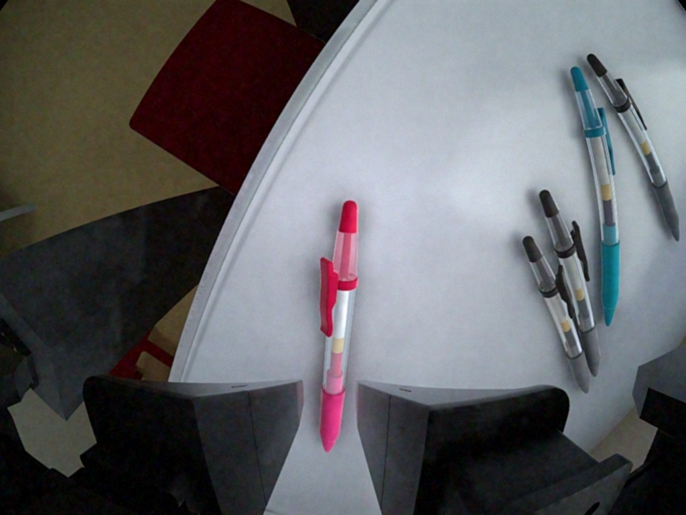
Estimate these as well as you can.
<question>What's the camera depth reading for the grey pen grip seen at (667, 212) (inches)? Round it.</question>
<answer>4</answer>
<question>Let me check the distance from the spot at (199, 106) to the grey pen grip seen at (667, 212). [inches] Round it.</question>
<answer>23</answer>
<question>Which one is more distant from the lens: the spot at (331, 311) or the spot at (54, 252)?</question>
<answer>spot at (54, 252)</answer>
